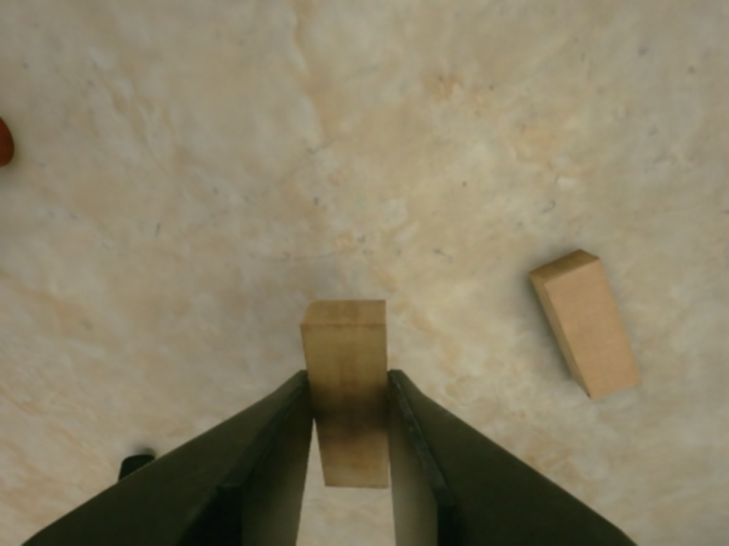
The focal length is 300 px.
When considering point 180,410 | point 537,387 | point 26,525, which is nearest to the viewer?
point 537,387

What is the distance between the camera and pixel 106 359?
0.19 meters

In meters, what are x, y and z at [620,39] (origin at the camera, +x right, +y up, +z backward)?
(0.098, 0.090, -0.113)

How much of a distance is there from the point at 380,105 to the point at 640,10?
10.0cm

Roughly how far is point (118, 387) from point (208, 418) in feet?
0.20

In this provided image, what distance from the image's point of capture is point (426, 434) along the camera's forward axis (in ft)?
0.20

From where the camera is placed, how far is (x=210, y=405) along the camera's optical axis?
0.20 meters

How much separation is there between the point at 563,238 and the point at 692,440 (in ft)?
0.53

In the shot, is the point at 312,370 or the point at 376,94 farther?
the point at 376,94

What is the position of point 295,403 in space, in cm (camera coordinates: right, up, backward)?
(-1.8, -3.4, -7.8)

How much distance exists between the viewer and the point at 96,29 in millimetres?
123

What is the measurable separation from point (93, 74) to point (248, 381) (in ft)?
0.56

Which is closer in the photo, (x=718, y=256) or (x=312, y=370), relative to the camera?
(x=312, y=370)

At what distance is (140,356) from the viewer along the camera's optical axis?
0.18 m

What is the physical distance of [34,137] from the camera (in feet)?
0.46

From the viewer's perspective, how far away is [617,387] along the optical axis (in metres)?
0.15

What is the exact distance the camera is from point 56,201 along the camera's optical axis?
151 millimetres
